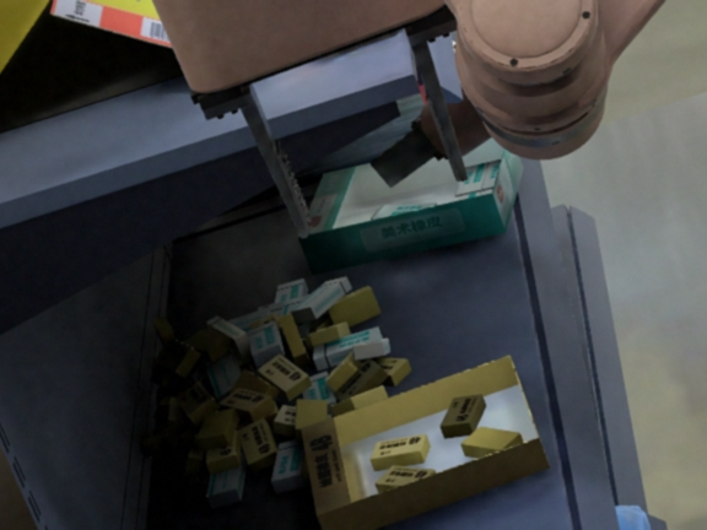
Pixel (301, 215) appears at a camera distance of 1.47 meters.
In the depth comparison of pixel (184, 471) and pixel (537, 179), the closer one is pixel (184, 471).
Depth-wise, of pixel (367, 20) and pixel (420, 249), the nearer is pixel (367, 20).
Seen from the camera, the yellow eraser at (350, 307) lies further off than pixel (68, 183) by about 0.50 meters.
The distance between the lens and pixel (506, 404) is 1.87 meters.
